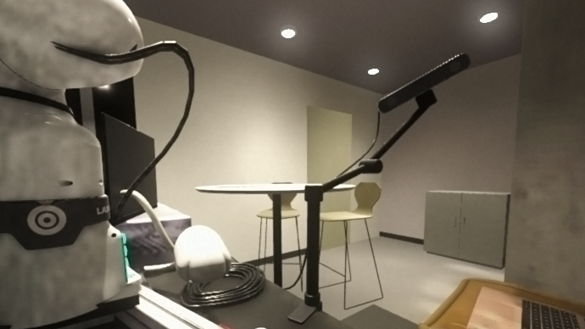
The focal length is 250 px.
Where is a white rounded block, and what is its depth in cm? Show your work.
Location: (197, 263)
Edge pixels: (173, 254), (229, 254)
Span in pixels = 229 - 173 = 56 px
Actual span ~ 11.6 cm
Depth = focal length * actual span / span in pixels = 250 * 11.6 / 56 = 51.8 cm
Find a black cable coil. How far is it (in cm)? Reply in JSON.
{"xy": [204, 302], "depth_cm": 43.3}
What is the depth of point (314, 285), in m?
0.43
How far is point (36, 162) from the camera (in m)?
0.28
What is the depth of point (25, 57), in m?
0.27
